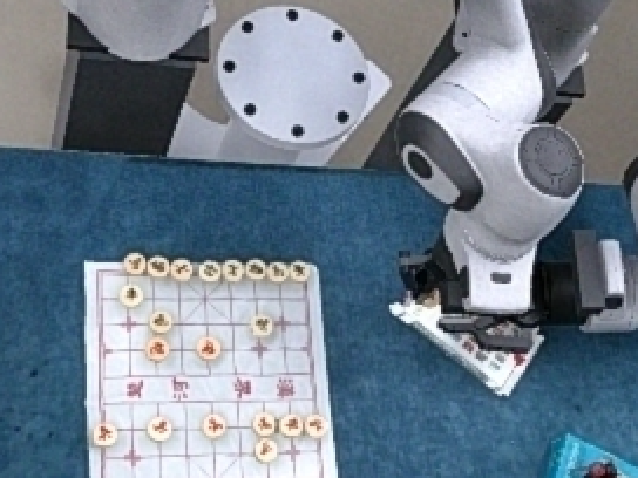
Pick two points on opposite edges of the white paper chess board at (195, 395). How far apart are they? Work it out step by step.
True size ≈ 26.5 cm
Endpoints: (86, 398), (327, 392)
Size in the image = √((327 − 86)² + (398 − 392)²) = 241 px
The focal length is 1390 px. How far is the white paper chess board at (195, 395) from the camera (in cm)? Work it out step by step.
Depth = focal length × true size / size in the image = 1390 × 26.5 / 241 = 152.8 cm
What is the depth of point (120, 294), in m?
1.526
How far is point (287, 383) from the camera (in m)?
1.550
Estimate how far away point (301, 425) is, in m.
1.524
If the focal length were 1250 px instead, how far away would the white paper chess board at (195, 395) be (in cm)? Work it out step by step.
Depth = focal length × true size / size in the image = 1250 × 26.5 / 241 = 137.4 cm
